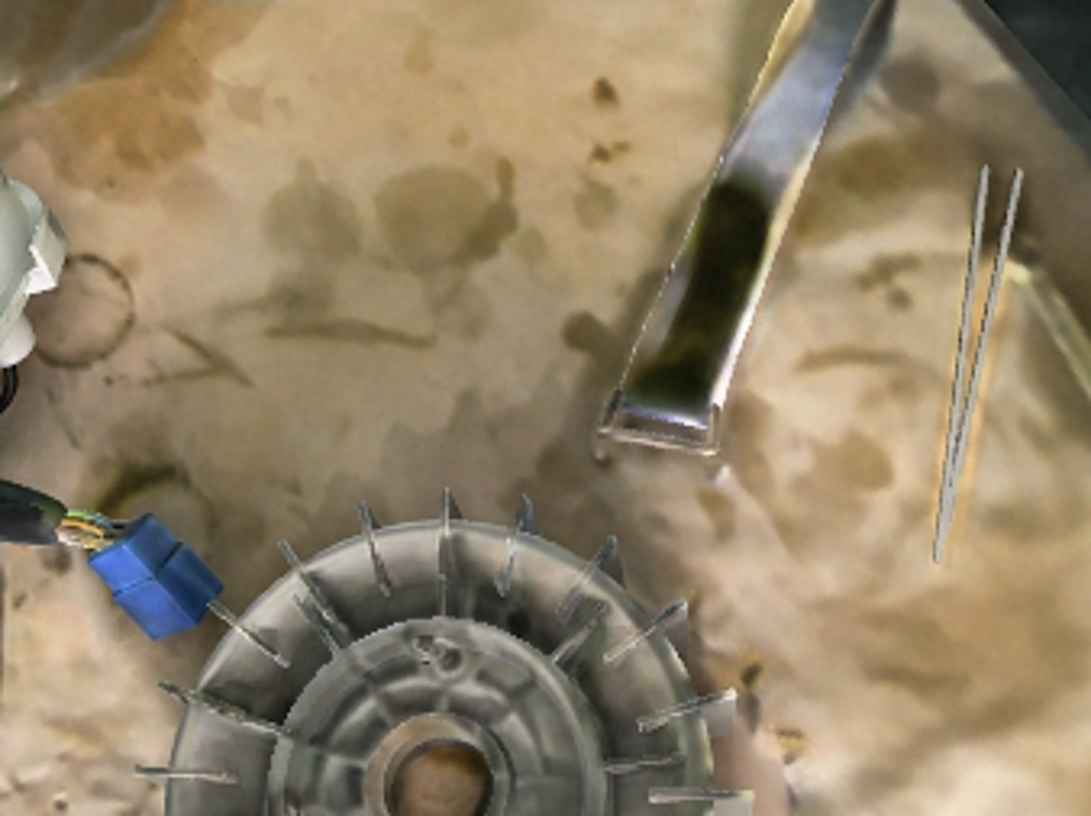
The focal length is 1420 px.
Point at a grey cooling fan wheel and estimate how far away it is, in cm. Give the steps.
Location: (450, 730)
Endpoints: (184, 707), (735, 707)
Span in the image = 735 - 184 = 551 px
Physical span: about 13.2 cm
Depth = focal length * physical span / span in the image = 1420 * 13.2 / 551 = 34.0 cm
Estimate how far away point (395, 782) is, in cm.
34.4
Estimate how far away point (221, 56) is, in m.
0.456
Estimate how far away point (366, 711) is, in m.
0.346
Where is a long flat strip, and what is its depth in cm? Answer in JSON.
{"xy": [773, 117], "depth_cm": 42.8}
